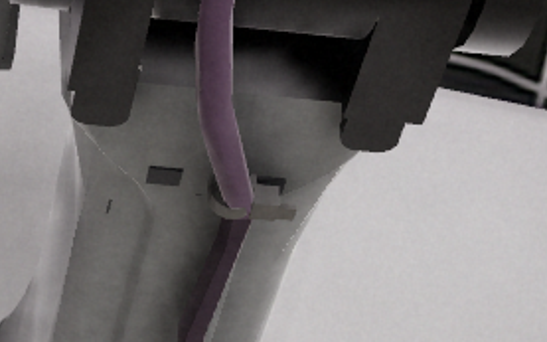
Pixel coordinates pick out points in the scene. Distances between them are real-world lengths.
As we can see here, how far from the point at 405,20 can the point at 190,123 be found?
0.05 metres

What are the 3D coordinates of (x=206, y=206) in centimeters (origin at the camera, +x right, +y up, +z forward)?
(-1.3, -0.7, 51.3)

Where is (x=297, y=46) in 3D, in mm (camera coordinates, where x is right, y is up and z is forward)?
(4, 23, 489)

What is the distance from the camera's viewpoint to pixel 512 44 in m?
0.46

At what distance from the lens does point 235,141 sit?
475 mm

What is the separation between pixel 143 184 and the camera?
0.51 m

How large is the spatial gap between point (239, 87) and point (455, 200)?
1.923 feet

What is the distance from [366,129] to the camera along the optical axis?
19.11 inches

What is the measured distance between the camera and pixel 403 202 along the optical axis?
1.05m

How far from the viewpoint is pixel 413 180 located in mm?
1068

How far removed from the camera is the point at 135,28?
1.501 feet

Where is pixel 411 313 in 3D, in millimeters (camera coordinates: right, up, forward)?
(52, -54, 995)

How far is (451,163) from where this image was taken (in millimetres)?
1083

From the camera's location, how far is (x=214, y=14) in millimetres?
441
